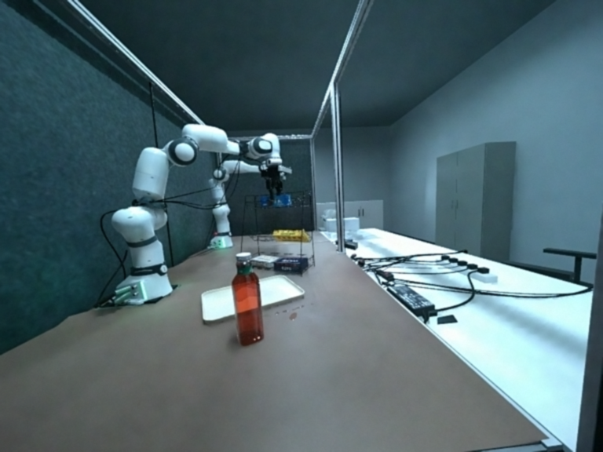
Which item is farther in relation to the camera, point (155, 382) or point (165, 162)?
point (165, 162)

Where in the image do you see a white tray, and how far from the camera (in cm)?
(272,291), 87.7 cm

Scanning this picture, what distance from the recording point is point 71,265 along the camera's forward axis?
795mm

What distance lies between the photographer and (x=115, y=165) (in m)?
1.032

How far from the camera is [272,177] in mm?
1165

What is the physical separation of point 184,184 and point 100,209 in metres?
0.832

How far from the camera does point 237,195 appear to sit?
101.66 inches

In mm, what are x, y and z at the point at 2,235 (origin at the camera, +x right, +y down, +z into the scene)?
(-890, 29, 608)

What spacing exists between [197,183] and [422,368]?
2118mm

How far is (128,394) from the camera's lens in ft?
1.386

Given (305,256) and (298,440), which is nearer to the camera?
(298,440)

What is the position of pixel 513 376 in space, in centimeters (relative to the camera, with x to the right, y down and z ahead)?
(44.7, 31.6, 42.9)

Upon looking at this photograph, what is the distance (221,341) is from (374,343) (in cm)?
41.8

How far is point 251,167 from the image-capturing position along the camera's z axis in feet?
6.378

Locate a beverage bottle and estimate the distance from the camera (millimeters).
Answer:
(250, 336), 547 millimeters

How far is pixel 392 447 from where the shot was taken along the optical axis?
1.010ft

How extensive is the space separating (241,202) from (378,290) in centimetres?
213.9

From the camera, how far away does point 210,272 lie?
1.192m

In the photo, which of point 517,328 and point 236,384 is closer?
point 236,384
